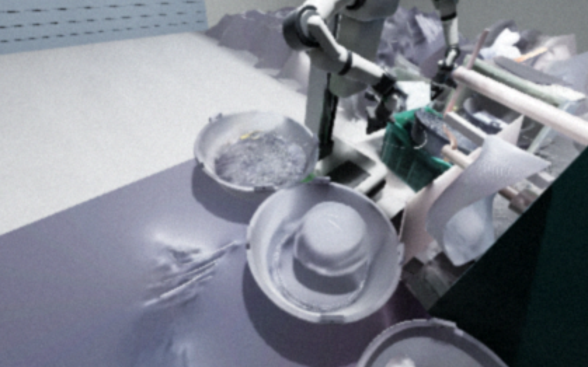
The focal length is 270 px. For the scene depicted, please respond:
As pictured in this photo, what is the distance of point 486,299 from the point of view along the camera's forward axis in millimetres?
627

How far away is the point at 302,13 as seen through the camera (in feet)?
1.884

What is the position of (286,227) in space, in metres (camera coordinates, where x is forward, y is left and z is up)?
(0.843, 0.013, -0.129)

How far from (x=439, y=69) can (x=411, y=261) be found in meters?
0.929

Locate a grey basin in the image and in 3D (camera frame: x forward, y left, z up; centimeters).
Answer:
[378, 293], at (64.5, -20.5, -25.9)

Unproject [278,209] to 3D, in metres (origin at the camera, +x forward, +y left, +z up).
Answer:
(0.799, 0.037, -0.070)

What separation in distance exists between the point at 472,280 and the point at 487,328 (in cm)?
12.1

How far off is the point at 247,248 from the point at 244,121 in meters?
0.549

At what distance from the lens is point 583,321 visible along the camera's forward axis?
450mm

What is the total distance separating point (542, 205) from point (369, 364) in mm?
450

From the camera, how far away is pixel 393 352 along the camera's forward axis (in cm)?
56.4

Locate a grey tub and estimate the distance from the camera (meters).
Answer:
(222, 128), 1.002 meters

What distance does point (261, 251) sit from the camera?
0.735 meters

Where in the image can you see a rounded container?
(350, 257)

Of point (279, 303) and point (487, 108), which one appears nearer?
point (279, 303)

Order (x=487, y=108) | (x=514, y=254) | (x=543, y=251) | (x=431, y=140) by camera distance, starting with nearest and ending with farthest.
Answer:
(x=543, y=251)
(x=514, y=254)
(x=431, y=140)
(x=487, y=108)

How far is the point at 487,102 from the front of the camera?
1572 millimetres

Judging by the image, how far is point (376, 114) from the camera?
34.75 inches

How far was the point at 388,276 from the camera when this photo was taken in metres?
0.668

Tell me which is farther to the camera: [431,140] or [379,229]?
[431,140]
